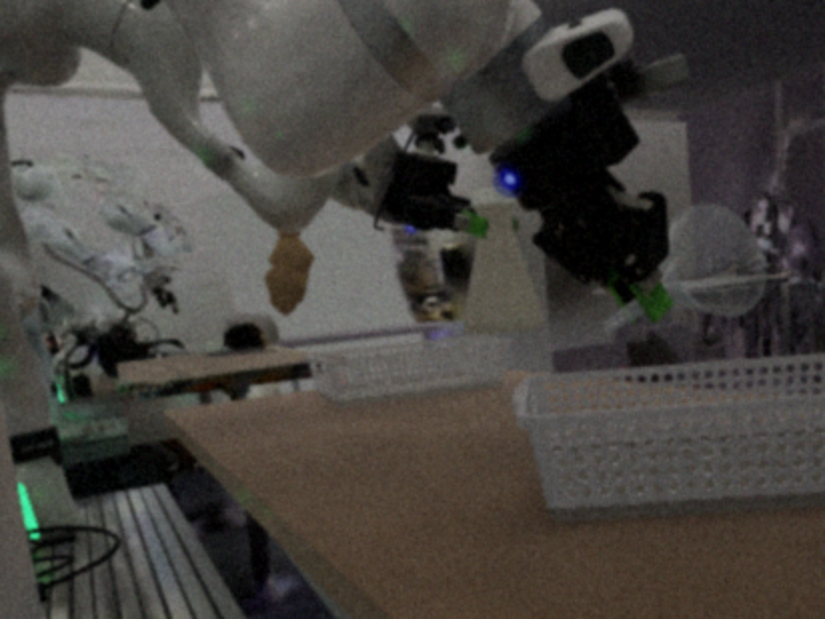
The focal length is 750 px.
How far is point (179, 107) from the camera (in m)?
0.936
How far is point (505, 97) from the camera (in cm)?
48.1
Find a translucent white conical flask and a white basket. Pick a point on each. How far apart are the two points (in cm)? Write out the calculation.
Translucent white conical flask: pixel (507, 309), depth ≈ 87.7 cm
White basket: pixel (587, 465), depth ≈ 47.4 cm
Offset in the image plane ≈ 14.8 cm
Depth offset = 87.7 − 47.4 = 40.3 cm
Total distance = √(offset in the image plane² + depth offset²) = √(14.8² + 40.3²) = 42.9 cm
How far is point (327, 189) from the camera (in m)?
0.984
